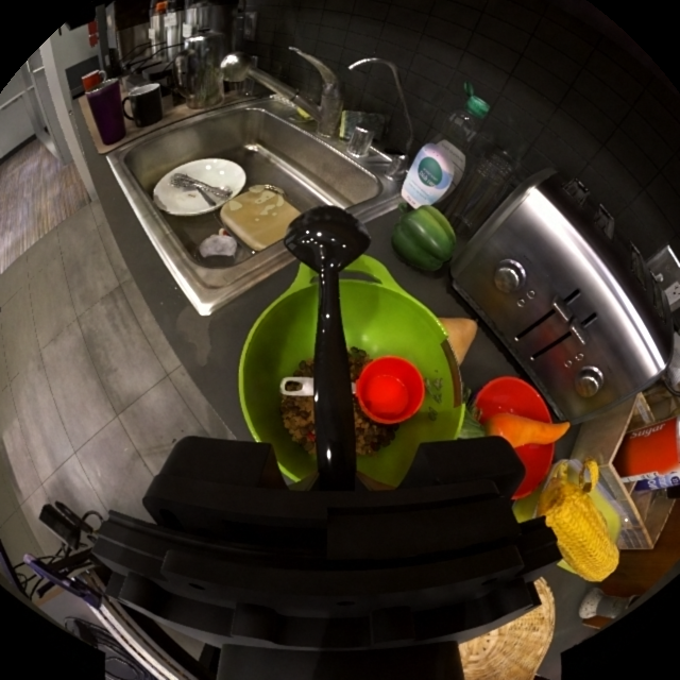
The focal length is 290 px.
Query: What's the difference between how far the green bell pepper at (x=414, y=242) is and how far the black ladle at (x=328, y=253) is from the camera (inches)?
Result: 7.1
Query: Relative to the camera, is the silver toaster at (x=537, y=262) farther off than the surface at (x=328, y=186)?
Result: No.
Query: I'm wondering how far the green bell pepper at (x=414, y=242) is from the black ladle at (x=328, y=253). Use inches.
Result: 8.7
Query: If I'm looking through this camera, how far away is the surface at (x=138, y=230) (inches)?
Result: 13.5
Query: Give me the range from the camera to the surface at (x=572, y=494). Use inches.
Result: 7.4
